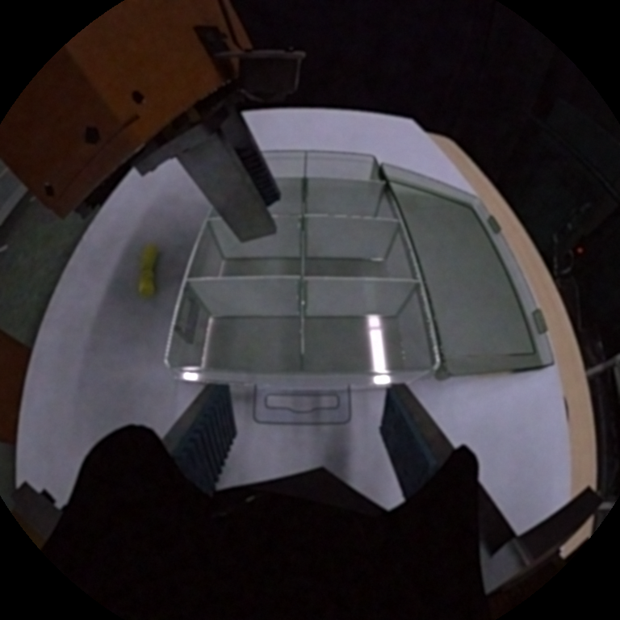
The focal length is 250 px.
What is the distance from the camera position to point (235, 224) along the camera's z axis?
0.128 meters

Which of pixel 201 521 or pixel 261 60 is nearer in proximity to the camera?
pixel 201 521

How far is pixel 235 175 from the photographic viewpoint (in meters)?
0.100

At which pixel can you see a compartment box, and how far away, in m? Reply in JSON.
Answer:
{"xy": [448, 324], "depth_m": 0.134}

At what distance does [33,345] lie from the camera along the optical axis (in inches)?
29.85

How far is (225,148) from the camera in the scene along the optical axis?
0.087m

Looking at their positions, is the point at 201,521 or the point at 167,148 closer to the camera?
the point at 201,521

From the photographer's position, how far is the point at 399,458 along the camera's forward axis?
0.065 metres

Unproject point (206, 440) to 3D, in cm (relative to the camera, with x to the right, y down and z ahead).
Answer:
(-3.0, 3.8, 6.1)

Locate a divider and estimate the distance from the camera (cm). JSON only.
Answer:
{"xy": [371, 294], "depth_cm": 13.6}

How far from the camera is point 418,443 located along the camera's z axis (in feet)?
0.179

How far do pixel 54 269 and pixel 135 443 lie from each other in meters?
1.988

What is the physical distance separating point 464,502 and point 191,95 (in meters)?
0.097

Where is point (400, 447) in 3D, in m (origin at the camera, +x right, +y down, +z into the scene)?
(0.028, 0.043, 0.066)

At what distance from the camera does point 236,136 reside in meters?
0.111

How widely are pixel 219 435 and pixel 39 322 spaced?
1725 mm

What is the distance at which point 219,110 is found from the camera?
0.069 meters

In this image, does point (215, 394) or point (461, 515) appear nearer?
point (461, 515)

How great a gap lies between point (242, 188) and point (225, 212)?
0.063 ft
